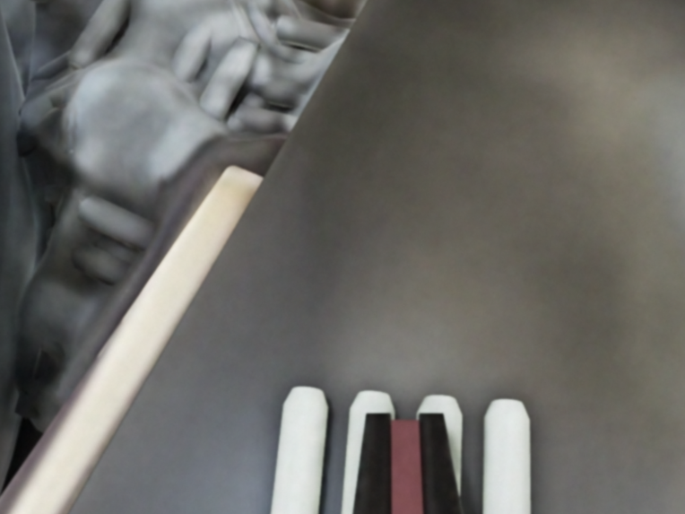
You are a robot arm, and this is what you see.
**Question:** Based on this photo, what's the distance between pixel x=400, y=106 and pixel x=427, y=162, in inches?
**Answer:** 0.6 in.

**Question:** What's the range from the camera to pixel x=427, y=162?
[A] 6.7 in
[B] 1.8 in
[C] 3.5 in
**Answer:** [A] 6.7 in

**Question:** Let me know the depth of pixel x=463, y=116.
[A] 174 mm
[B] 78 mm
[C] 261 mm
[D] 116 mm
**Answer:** [A] 174 mm

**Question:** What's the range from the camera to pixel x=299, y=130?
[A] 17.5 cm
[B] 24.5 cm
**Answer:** [A] 17.5 cm

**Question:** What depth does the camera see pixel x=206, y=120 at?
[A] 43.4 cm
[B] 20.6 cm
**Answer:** [B] 20.6 cm

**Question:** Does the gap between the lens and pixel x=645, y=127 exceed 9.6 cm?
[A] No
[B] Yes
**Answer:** [B] Yes

